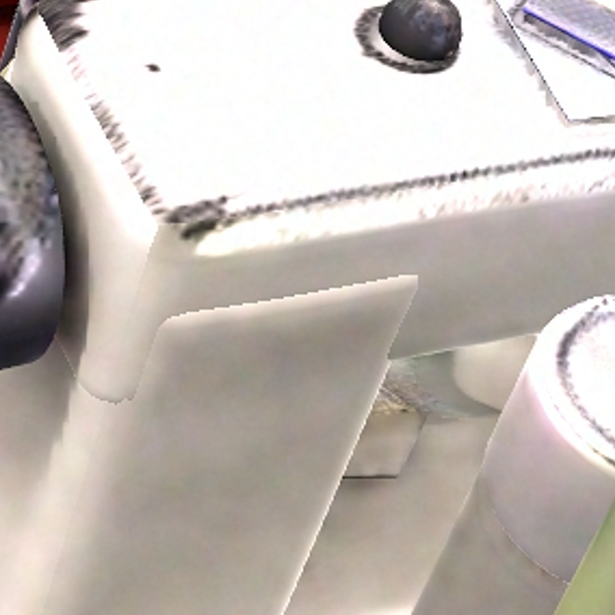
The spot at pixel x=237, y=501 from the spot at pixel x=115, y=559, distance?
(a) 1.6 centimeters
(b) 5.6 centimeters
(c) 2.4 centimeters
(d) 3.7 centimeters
d

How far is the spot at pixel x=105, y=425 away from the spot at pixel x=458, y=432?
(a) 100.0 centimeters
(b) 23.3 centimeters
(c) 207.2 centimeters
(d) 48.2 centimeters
b

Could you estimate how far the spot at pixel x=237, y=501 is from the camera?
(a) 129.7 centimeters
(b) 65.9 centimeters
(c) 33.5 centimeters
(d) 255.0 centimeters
b

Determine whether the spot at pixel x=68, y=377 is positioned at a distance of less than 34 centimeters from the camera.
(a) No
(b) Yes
a

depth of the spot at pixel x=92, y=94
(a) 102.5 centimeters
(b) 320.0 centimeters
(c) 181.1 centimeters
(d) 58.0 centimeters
d

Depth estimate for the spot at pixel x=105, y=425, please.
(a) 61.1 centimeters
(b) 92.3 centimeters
a

